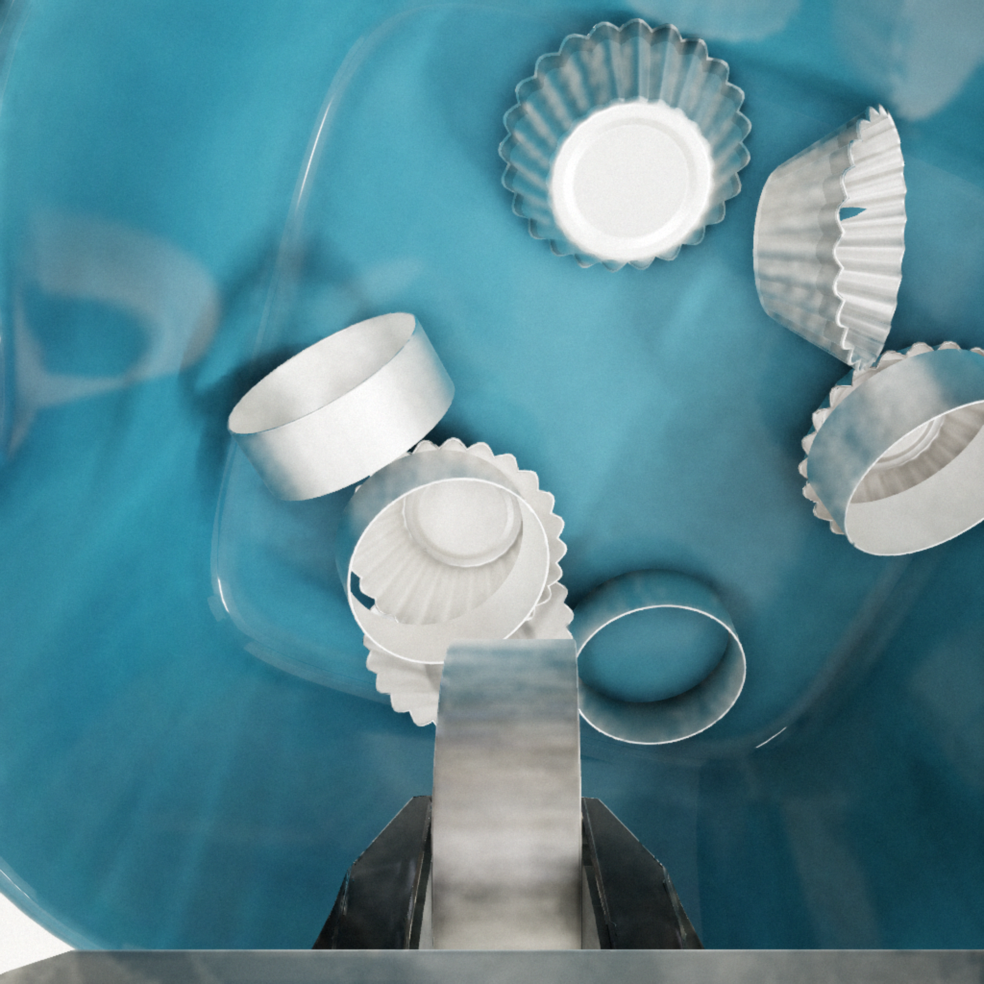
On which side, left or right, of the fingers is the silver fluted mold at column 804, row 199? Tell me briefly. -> Right!
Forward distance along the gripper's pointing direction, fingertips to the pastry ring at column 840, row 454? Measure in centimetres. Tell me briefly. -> Approximately 10.0cm.
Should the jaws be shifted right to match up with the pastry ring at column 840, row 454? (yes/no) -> Yes.
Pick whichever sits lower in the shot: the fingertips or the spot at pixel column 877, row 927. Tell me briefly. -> The spot at pixel column 877, row 927 is lower in the shot.
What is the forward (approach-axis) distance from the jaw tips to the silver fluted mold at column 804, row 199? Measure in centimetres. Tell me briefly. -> About 10.6cm along the axis.
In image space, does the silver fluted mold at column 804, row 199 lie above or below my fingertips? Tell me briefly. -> In the 2D image, the silver fluted mold at column 804, row 199 is above the fingertips.
